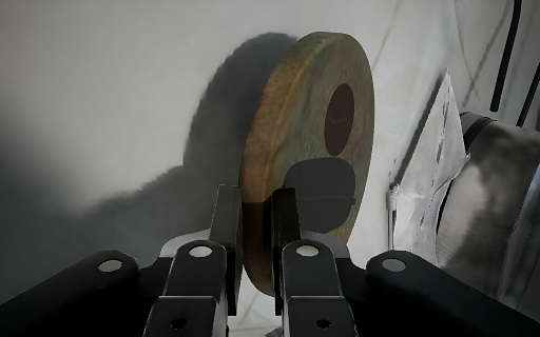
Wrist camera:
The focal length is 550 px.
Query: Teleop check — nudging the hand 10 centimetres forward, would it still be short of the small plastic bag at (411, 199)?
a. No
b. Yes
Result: b. Yes
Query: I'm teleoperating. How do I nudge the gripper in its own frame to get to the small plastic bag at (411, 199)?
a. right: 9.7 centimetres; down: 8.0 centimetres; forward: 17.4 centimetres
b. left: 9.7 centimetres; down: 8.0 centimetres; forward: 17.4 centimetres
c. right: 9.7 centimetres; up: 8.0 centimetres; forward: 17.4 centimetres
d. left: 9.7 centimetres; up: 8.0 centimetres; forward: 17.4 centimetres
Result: a. right: 9.7 centimetres; down: 8.0 centimetres; forward: 17.4 centimetres
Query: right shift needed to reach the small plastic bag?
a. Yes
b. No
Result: a. Yes
